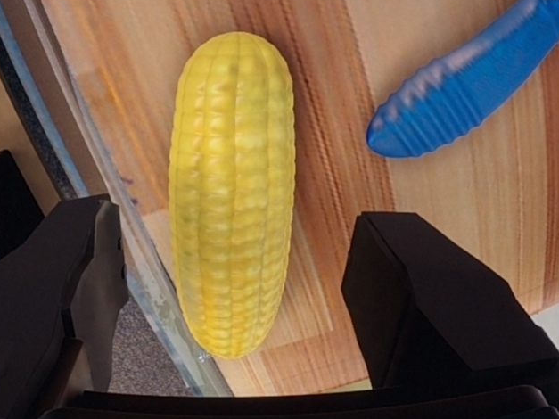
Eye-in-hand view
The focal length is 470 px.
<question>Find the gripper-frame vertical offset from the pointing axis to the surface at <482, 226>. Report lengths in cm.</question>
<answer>2.4 centimeters down</answer>
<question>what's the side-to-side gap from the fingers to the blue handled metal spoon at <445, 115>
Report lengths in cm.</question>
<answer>5.4 centimeters right</answer>
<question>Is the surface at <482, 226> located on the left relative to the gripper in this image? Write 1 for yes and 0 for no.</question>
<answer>0</answer>
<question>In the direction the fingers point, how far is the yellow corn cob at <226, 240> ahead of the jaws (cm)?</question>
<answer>About 1.6 centimeters</answer>
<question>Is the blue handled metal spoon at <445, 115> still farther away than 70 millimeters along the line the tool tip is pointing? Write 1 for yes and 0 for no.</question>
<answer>0</answer>
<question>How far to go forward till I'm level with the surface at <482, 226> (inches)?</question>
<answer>About 1.9 inches</answer>
